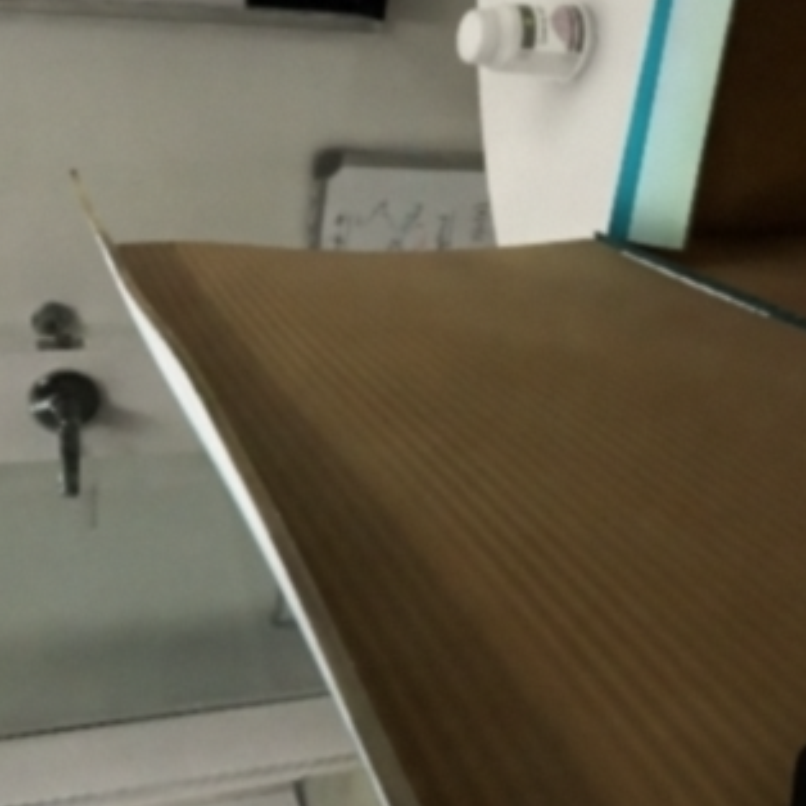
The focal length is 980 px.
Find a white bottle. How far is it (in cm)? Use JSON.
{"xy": [486, 34], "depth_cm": 55.0}
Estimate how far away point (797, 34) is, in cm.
28.4
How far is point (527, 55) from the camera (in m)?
0.56
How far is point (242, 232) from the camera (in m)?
1.46
